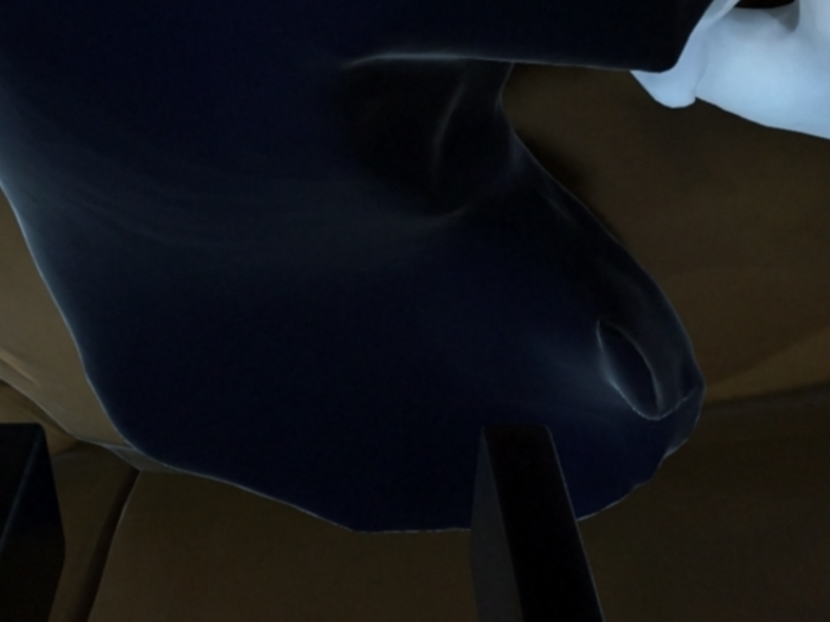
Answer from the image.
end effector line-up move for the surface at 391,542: Right by 41 mm and down by 283 mm.
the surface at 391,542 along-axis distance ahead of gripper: 243 mm.
